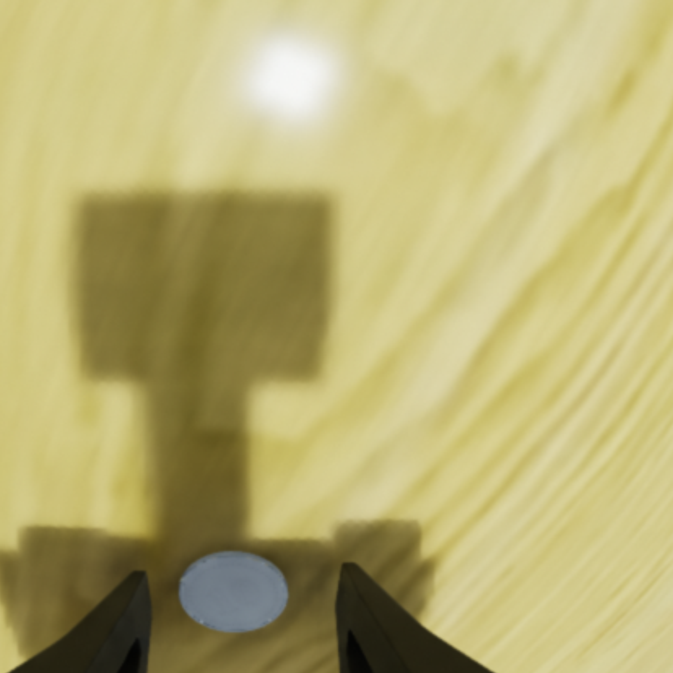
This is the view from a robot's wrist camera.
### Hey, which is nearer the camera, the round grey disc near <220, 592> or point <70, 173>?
point <70, 173>

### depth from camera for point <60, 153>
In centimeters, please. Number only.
8.0

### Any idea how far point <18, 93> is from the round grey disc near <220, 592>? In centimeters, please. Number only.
11.2

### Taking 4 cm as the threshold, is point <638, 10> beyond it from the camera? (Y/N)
Y

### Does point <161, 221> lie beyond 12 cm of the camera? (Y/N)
N

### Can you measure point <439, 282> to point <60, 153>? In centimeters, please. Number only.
7.1

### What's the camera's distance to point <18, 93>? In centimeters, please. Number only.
7.5

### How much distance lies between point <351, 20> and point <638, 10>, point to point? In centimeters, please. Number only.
6.3

